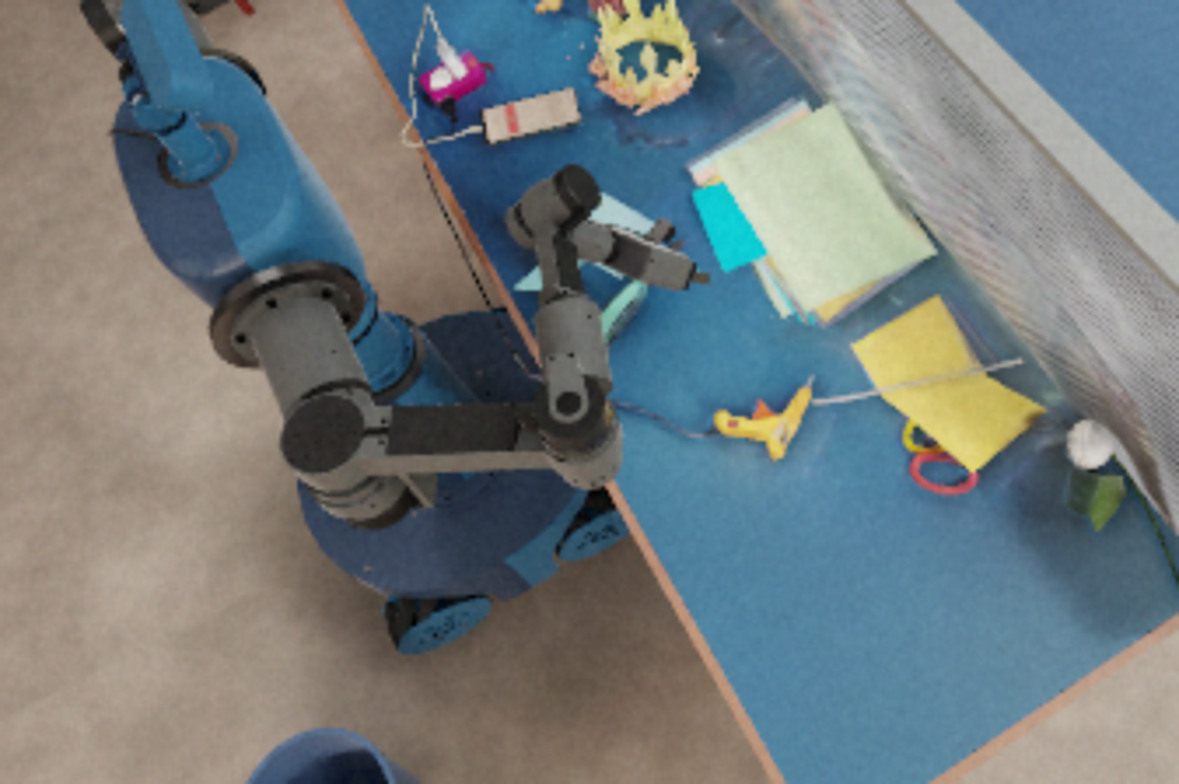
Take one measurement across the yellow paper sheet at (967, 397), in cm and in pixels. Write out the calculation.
Actual size ≈ 11.4 cm
Edge pixels: (934, 437), (986, 375)
Size in the image = √((986 − 934)² + (437 − 375)²) = 81 px
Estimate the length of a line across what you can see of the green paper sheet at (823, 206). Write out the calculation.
Actual size ≈ 21.2 cm
Edge pixels: (763, 244), (881, 171)
Size in the image = √((881 − 763)² + (244 − 171)²) = 139 px
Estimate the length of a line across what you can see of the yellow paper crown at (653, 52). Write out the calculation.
Actual size ≈ 15.7 cm
Edge pixels: (598, 46), (696, 58)
Size in the image = √((696 − 598)² + (58 − 46)²) = 99 px
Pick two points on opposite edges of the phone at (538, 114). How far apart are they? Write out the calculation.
Actual size ≈ 15.6 cm
Edge pixels: (483, 128), (576, 105)
Size in the image = √((576 − 483)² + (128 − 105)²) = 96 px
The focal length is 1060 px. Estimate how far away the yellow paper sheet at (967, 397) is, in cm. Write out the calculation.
Distance = focal length × actual size ÷ size in the image = 1060 × 11.4 ÷ 81 = 149.2 cm
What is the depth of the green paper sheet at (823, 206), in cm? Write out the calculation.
Distance = focal length × actual size ÷ size in the image = 1060 × 21.2 ÷ 139 = 161.7 cm
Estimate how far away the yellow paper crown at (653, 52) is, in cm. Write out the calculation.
Distance = focal length × actual size ÷ size in the image = 1060 × 15.7 ÷ 99 = 168.1 cm
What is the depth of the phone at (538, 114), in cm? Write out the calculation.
Distance = focal length × actual size ÷ size in the image = 1060 × 15.6 ÷ 96 = 172.2 cm
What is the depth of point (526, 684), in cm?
202.8
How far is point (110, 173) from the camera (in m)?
2.748
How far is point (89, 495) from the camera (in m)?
2.313
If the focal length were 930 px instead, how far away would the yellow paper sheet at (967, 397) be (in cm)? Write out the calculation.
Distance = focal length × actual size ÷ size in the image = 930 × 11.4 ÷ 81 = 130.9 cm
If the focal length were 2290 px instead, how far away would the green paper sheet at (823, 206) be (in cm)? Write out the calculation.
Distance = focal length × actual size ÷ size in the image = 2290 × 21.2 ÷ 139 = 349.3 cm
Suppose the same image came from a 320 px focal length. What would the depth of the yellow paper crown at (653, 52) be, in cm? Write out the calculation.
Distance = focal length × actual size ÷ size in the image = 320 × 15.7 ÷ 99 = 50.7 cm
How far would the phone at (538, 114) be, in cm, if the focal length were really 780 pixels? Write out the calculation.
Distance = focal length × actual size ÷ size in the image = 780 × 15.6 ÷ 96 = 126.8 cm
